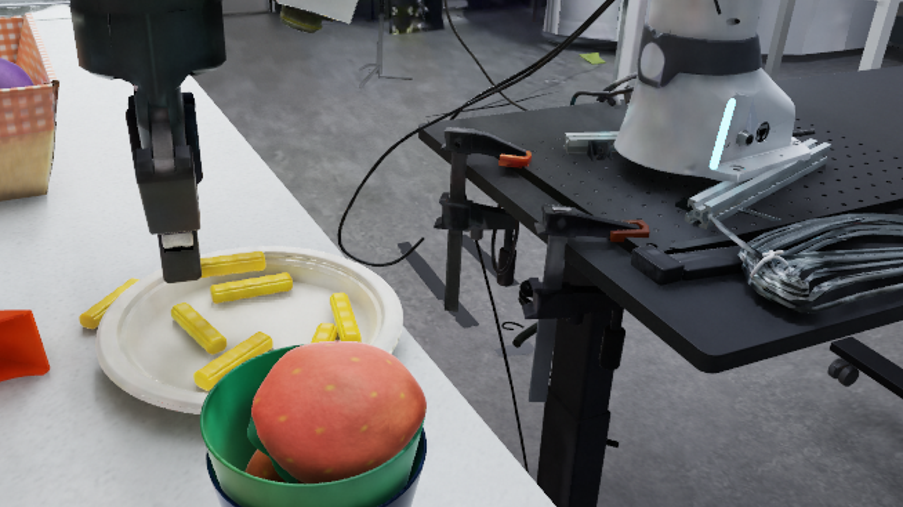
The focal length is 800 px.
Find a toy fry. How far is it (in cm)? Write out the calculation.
Location: (236, 264)
Opposite edges: (201, 267), (264, 260)
Size in the image = sqrt((264 - 201)^2 + (267 - 260)^2) = 63 px
Real size ≈ 3.7 cm
Depth = focal length * real size / size in the image = 800 * 3.7 / 63 = 47.0 cm
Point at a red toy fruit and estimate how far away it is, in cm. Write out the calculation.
Location: (311, 424)
Opposite edges: (275, 469), (391, 353)
Size in the image = sqrt((391 - 275)^2 + (469 - 353)^2) = 164 px
Real size ≈ 5.7 cm
Depth = focal length * real size / size in the image = 800 * 5.7 / 164 = 27.8 cm
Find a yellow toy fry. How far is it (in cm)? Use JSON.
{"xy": [207, 332], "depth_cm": 47.5}
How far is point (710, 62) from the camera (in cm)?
80.5
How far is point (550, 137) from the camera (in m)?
1.013
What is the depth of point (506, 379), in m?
1.901
